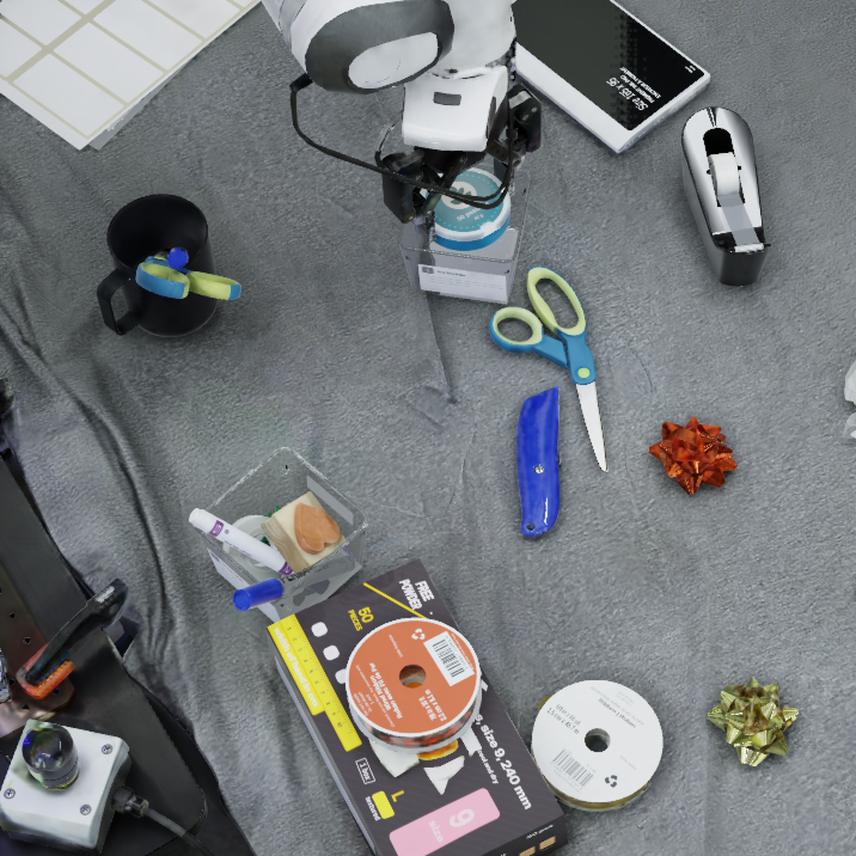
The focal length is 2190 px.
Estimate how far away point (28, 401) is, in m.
1.806
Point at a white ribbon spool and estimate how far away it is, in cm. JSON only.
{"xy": [619, 726], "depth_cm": 167.1}
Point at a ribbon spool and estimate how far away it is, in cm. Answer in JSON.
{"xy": [384, 661], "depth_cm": 162.3}
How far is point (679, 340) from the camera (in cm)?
188.2
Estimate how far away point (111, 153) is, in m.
1.972
